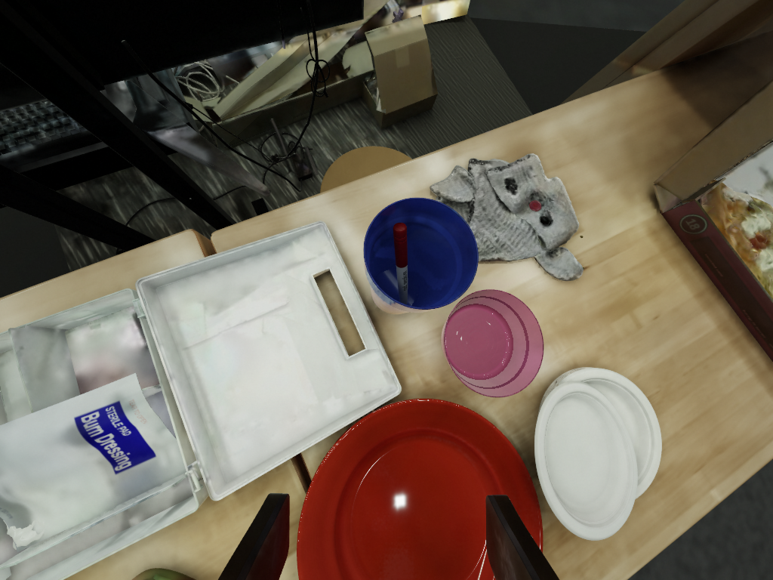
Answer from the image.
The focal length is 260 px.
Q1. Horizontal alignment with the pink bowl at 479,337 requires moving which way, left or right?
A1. right

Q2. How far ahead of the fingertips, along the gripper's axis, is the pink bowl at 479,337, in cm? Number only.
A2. 24

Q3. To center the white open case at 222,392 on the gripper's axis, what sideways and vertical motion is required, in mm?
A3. 181 to the left, then 29 down

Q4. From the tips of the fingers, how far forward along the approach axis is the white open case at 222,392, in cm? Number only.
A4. 19

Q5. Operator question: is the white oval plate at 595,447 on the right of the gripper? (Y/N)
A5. Y.

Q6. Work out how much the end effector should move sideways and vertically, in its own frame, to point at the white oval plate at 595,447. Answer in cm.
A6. 25 to the right, then 11 down

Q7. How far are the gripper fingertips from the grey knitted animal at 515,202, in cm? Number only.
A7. 39

